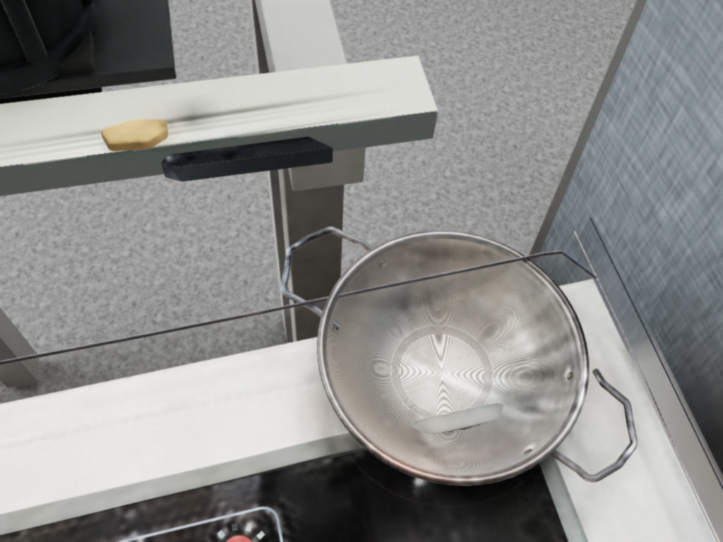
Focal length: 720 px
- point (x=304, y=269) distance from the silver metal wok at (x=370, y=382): 11.3 in.
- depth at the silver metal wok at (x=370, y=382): 11.1 in.
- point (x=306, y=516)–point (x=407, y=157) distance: 38.3 in.
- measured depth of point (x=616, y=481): 10.7 in.
